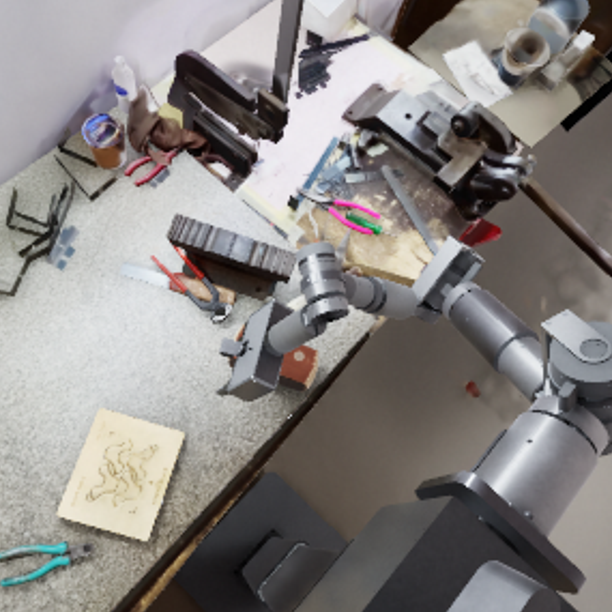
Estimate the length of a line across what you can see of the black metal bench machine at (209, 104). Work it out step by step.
Real size: about 28.3 cm
Opposite edges: (174, 60), (257, 162)
Size in the image = sqrt((257 - 174)^2 + (162 - 60)^2) = 132 px
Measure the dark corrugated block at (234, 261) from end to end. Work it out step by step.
Real size: about 25.3 cm
Opposite edges: (167, 239), (289, 280)
Size in the image = sqrt((289 - 167)^2 + (280 - 239)^2) = 129 px
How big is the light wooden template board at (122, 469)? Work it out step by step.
Real size: about 20.5 cm
Opposite edges: (103, 527), (139, 418)
Size in the image = sqrt((139 - 103)^2 + (527 - 418)^2) = 115 px
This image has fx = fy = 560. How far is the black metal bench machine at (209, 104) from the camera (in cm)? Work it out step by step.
Depth = focal length * real size / size in the image = 560 * 28.3 / 132 = 120.1 cm
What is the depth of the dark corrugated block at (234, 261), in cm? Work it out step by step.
Depth = focal length * real size / size in the image = 560 * 25.3 / 129 = 109.8 cm
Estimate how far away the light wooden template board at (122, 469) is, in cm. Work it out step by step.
Depth = focal length * real size / size in the image = 560 * 20.5 / 115 = 99.8 cm
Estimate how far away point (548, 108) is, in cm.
162.7
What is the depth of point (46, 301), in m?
1.139
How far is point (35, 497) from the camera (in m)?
1.031
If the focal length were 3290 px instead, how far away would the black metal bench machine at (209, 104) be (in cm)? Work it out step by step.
Depth = focal length * real size / size in the image = 3290 * 28.3 / 132 = 705.4 cm
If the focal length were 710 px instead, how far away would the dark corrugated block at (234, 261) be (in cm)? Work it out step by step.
Depth = focal length * real size / size in the image = 710 * 25.3 / 129 = 139.2 cm
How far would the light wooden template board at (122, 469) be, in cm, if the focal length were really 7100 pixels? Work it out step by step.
Depth = focal length * real size / size in the image = 7100 * 20.5 / 115 = 1265.7 cm
